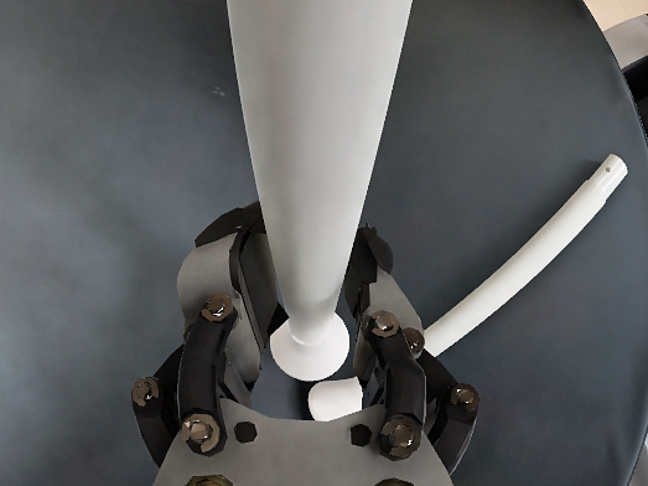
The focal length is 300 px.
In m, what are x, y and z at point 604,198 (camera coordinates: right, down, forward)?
(0.235, -0.040, 0.178)

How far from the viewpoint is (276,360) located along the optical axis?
9.10 inches

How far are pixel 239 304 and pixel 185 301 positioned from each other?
0.71 inches

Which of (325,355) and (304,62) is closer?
(304,62)

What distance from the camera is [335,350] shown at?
0.218 meters

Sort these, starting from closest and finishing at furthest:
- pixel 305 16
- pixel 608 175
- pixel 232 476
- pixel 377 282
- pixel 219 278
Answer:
pixel 305 16 < pixel 232 476 < pixel 219 278 < pixel 377 282 < pixel 608 175

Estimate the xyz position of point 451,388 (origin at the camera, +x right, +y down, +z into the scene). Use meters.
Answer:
(0.036, 0.041, 0.074)

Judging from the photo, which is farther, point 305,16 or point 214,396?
point 214,396

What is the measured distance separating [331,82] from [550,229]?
0.822 feet

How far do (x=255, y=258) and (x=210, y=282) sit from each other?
19 mm

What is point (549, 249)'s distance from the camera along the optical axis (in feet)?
0.662

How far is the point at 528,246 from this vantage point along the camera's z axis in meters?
0.216

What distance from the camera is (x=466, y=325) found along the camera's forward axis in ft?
0.775

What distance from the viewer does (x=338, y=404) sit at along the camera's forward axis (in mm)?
283

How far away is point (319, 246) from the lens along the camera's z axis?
7.4 cm

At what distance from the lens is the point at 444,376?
0.081m

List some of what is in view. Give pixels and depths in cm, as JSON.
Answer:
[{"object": "white leg segment", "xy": [309, 139], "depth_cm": 4.5}]

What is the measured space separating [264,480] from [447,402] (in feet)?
0.171
